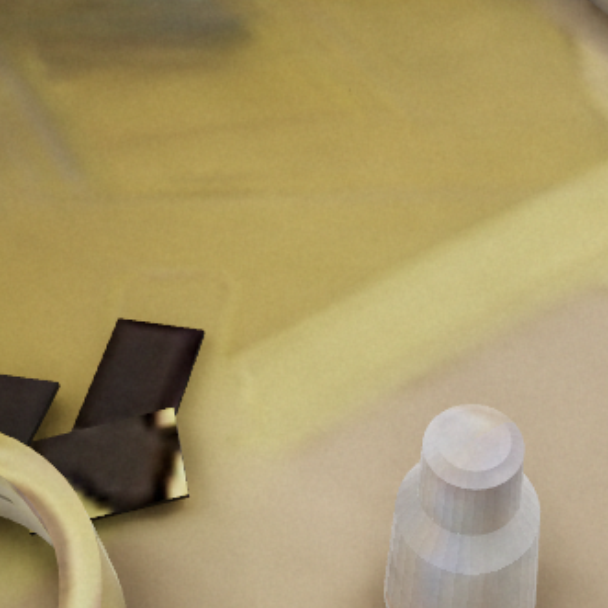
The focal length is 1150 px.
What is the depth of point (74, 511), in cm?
23.2
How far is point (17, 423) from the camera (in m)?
0.27
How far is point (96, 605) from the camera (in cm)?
22.0
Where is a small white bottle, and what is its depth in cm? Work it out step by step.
Location: (491, 585)
Edge pixels: (387, 555), (536, 574)
Size in pixels = sqrt((536 - 387)**2 + (574 - 555)**2) = 150 px
Physical size ~ 2.9 cm
Distance from the camera = focal length * physical size / size in pixels = 1150 * 2.9 / 150 = 22.2 cm
